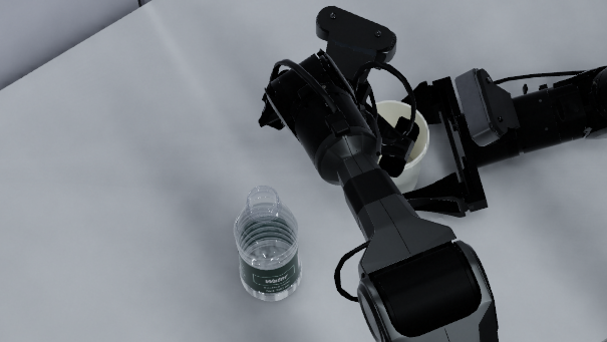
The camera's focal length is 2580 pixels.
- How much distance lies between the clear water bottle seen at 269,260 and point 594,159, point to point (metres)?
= 0.37
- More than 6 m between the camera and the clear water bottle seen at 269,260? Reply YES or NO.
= NO
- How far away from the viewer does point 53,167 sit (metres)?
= 2.62
